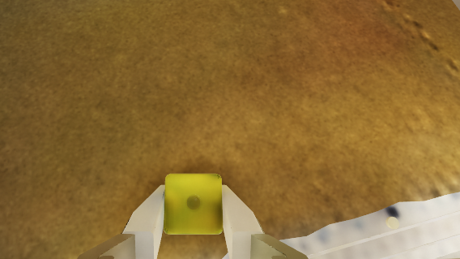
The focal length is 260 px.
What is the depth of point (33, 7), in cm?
25.8
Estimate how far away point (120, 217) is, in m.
0.19
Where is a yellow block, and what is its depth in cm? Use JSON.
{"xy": [182, 208], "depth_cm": 15.3}
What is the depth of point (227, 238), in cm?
13.3
